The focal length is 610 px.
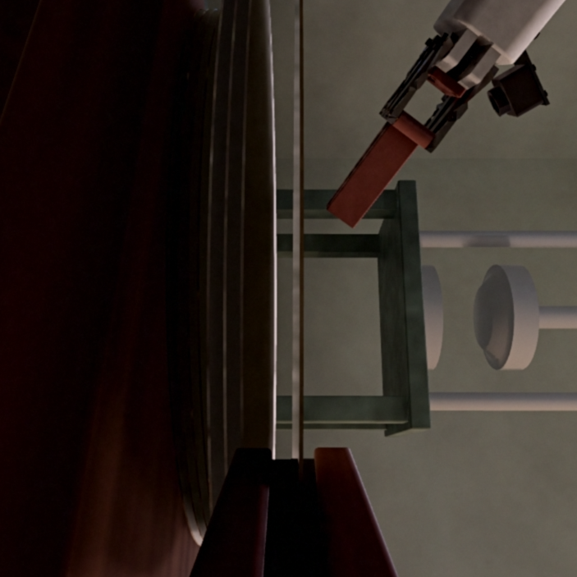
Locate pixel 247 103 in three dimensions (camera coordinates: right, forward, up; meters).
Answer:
(-0.007, 0.100, 0.030)

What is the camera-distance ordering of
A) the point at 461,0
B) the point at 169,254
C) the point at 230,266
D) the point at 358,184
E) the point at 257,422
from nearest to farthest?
the point at 230,266
the point at 257,422
the point at 169,254
the point at 461,0
the point at 358,184

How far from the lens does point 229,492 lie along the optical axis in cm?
6.2

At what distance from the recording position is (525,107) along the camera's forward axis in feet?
1.128

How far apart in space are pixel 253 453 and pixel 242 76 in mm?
81

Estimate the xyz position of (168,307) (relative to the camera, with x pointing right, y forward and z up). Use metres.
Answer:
(-0.030, 0.151, -0.005)

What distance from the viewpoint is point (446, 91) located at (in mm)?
356

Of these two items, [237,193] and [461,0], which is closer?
[237,193]

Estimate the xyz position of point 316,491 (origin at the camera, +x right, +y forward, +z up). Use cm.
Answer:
(0.3, 6.4, -2.1)

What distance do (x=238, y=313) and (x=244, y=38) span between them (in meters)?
0.058

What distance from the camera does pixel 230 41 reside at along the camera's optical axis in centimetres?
12.3

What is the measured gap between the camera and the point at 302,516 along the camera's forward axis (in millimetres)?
59

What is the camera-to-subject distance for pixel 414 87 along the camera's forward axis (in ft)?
1.084

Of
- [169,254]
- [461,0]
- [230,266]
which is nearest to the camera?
[230,266]

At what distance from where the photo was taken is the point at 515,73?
1.111 ft

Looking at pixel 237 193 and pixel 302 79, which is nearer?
pixel 302 79

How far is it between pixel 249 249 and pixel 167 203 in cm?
5.3

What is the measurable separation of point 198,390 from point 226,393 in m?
0.076

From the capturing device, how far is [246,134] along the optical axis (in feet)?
0.322

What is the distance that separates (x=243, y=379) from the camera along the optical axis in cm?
9.2

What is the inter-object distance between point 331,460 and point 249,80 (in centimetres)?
6.8

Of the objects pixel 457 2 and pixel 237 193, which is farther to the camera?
pixel 457 2

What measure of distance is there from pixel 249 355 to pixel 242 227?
0.025 metres
